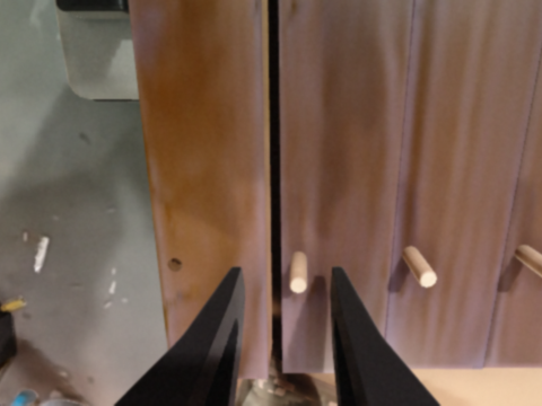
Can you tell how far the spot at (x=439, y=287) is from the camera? 128 mm
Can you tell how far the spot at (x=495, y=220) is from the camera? 119 mm
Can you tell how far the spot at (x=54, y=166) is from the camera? 1079 mm
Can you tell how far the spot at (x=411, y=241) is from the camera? 124 mm
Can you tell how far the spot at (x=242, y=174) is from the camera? 122 mm
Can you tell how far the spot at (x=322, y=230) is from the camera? 125 mm
